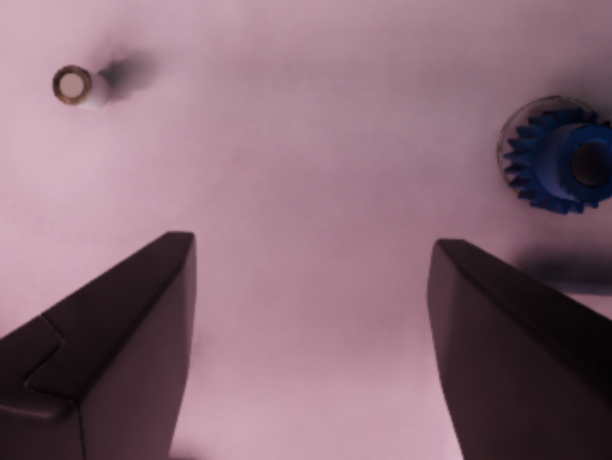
Say the depth of pixel [573, 48].
Roughly 6.6 in.
is pixel [578, 289] behind pixel [529, 363] depth-wise
Yep.
Tell me how far into the scene the small blue gear at [541, 180] sits, measured from the camera.
Roughly 6.2 in.
In this picture, how far from the camera is pixel [327, 359]?
Roughly 6.8 in.
How far away from the viewer does pixel [284, 349] sit?
Roughly 6.7 in.
Kindly provide the distance between the small blue gear at [541, 180] and pixel [529, 363].
Roughly 3.4 in.
Taking depth into account, what's the distance between pixel [235, 228] and pixel [573, 48]?
Roughly 3.2 in.
For this image, determine the depth of pixel [235, 228].
Roughly 6.6 in.
